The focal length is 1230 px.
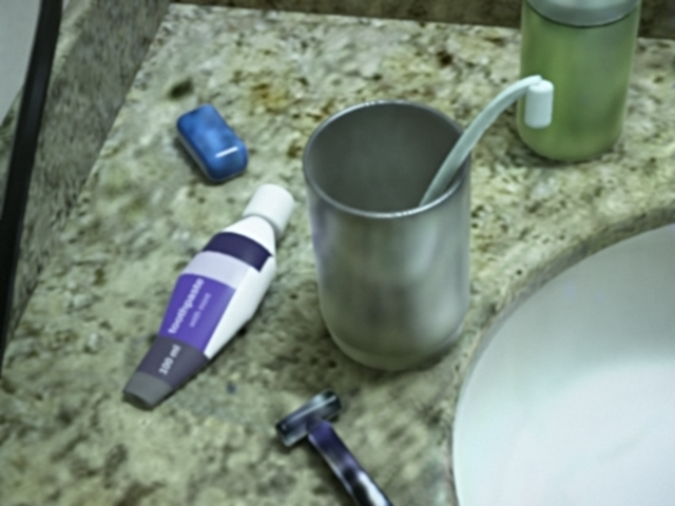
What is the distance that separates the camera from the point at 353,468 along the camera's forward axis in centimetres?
54.0

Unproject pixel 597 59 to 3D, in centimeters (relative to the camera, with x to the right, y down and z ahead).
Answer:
(13.2, -9.9, 62.4)

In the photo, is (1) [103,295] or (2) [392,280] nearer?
(2) [392,280]

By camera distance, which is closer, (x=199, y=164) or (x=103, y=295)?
(x=103, y=295)

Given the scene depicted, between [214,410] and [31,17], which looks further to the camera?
[31,17]

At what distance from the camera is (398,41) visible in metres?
0.761

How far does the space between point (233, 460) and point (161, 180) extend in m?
0.193

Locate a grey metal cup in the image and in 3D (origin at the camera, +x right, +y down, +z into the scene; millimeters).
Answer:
[389,308], at (24, 25, 555)

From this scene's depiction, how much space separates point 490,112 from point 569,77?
6.25 inches

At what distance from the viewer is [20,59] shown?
0.637 metres

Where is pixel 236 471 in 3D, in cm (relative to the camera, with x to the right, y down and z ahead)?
(-4.6, 10.1, 56.5)

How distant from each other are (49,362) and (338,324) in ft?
0.493

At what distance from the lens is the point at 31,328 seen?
2.070 feet

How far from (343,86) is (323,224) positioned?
22.3 cm

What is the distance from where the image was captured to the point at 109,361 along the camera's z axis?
613 mm

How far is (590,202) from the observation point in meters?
0.660

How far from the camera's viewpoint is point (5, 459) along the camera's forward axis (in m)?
0.579

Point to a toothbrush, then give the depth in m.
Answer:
(543, 89), 0.472 m

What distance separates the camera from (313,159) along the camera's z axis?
0.548m

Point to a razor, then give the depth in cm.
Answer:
(319,410), 56.9 cm
